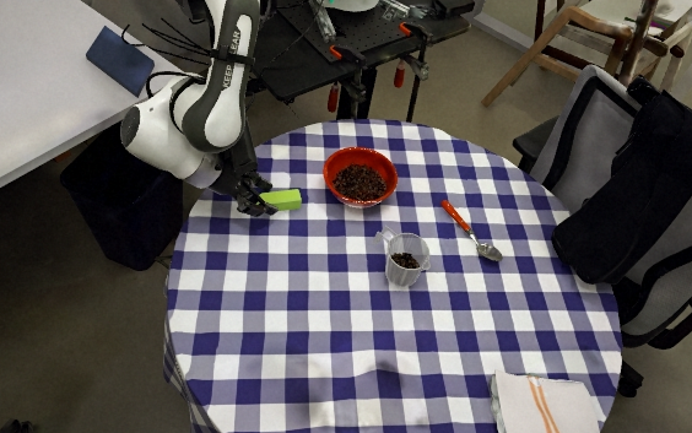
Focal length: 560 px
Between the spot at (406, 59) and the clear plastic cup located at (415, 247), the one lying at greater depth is the spot at (406, 59).
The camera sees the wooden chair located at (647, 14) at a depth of six feet.
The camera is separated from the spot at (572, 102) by four feet.
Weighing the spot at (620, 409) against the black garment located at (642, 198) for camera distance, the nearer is the black garment located at (642, 198).
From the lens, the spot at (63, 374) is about five feet away.
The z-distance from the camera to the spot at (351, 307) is four feet.
